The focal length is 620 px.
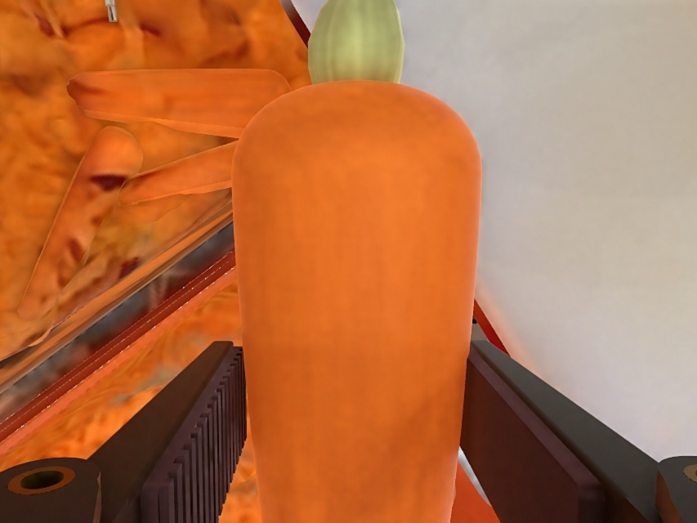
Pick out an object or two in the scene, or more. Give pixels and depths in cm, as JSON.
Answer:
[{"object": "whole orange carrot", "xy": [336, 393], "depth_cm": 11.4}]

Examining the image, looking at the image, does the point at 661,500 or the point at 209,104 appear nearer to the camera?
the point at 661,500

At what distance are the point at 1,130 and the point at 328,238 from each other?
324mm

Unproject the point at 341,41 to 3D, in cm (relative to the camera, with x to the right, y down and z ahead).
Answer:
(-0.1, -4.3, 12.2)

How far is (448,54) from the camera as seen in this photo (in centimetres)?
21.7

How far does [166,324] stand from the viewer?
28.9cm

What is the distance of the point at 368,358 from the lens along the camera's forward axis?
0.113m

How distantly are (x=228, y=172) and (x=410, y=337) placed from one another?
311 millimetres

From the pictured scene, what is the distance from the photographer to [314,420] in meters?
0.117

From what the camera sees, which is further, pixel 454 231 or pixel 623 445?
pixel 454 231

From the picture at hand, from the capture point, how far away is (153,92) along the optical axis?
0.372m

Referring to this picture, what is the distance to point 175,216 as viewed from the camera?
0.400m

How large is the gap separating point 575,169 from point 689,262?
0.193 feet

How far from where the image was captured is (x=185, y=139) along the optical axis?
39.8 cm

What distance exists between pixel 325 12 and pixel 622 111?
0.152 metres

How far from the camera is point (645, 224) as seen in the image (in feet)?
0.771

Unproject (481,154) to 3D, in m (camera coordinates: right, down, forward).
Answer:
(0.047, -0.038, 0.219)

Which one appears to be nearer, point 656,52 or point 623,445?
point 623,445
